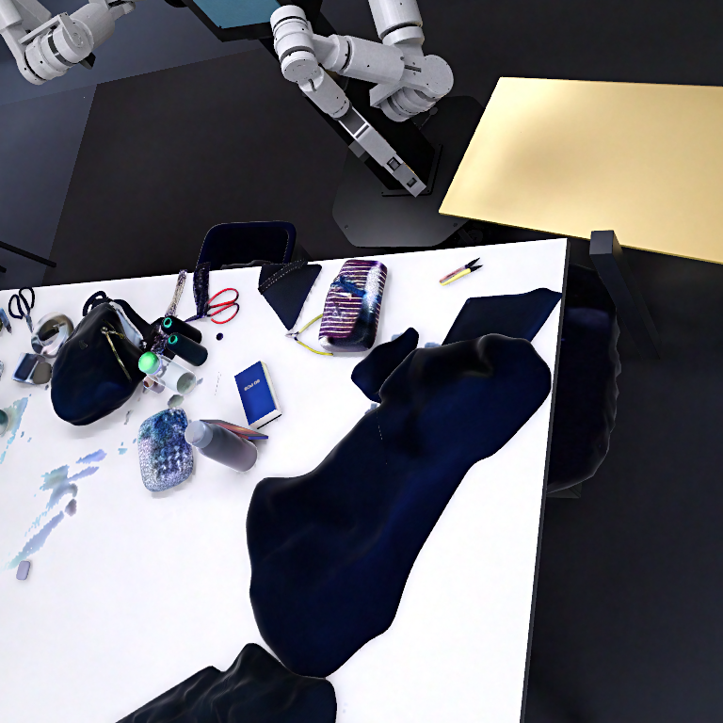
**Any idea how far the dark curved strip seen at (200, 302) is from the black handbag seen at (89, 391)? Use meters. Use a full sentence.**
The distance from the dark curved strip seen at (200, 302) to the black handbag seen at (89, 391) is 0.36 metres.

**What's nearer the camera in this picture, the dark curved strip seen at (200, 302) or the spot at pixel (509, 518)? Use a full sentence.**
Of the dark curved strip seen at (200, 302) and the spot at pixel (509, 518), the lower depth value goes to the spot at pixel (509, 518).

**Based on this photo, what's the distance between the gray water flask seen at (244, 450) and the dark fabric seen at (276, 290)? Use meters. Use a full sentence.**
The 3D distance between the gray water flask seen at (244, 450) and the dark fabric seen at (276, 290) comes to 0.44 metres.

**Given the large black garment seen at (319, 552) and the black handbag seen at (89, 391), return the one farther from the camera. Use a full sentence.**
In this photo, of the large black garment seen at (319, 552) and the black handbag seen at (89, 391), the more distant one is the black handbag.

**Of the spot at pixel (463, 698) and the purple striped pouch seen at (361, 305), which one is farther from the camera? Use a full sentence.**
Comparing the spot at pixel (463, 698) and the purple striped pouch seen at (361, 305), the more distant object is the purple striped pouch seen at (361, 305).

**How far is the purple striped pouch seen at (361, 305) from the large black garment seen at (319, 552)? Use meters. Use a full sentence.**
A straight line from the purple striped pouch seen at (361, 305) to the large black garment seen at (319, 552) would be 0.57 metres long.

**What's the z-distance of the spot at pixel (62, 316) from the camera? Use meters. Use a full sentence.**
From the viewpoint of this photo, the spot at pixel (62, 316) is 2.88 metres away.

